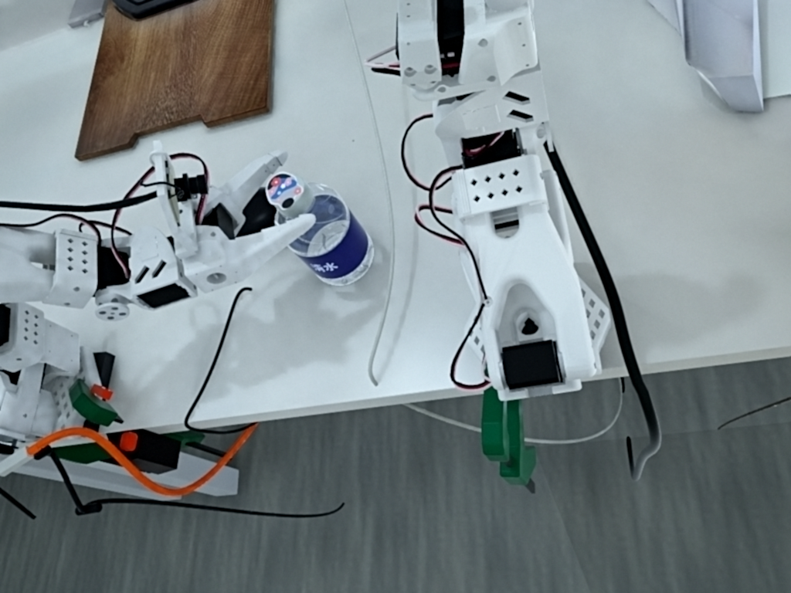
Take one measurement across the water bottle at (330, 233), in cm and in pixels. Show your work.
True size ≈ 5.7 cm
Edges: (303, 261), (352, 212)
Apparent size = √((352 − 303)² + (261 − 212)²) = 69 px
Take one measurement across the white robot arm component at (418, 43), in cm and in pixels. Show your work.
True size ≈ 1.8 cm
Edges: (398, 45), (437, 43)
Apparent size = √((437 − 398)² + (45 − 43)²) = 39 px
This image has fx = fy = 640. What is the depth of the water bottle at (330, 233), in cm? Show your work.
Distance = focal length × true size ÷ apparent size = 640 × 5.7 ÷ 69 = 52.9 cm
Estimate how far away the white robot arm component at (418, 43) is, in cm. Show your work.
Distance = focal length × true size ÷ apparent size = 640 × 1.8 ÷ 39 = 29.5 cm
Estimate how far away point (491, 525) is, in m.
1.143
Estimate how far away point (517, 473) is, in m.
0.499
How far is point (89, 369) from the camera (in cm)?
59.9
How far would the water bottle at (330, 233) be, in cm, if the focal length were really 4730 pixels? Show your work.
Distance = focal length × true size ÷ apparent size = 4730 × 5.7 ÷ 69 = 390.7 cm
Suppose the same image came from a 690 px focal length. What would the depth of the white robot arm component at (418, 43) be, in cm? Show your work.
Distance = focal length × true size ÷ apparent size = 690 × 1.8 ÷ 39 = 31.8 cm
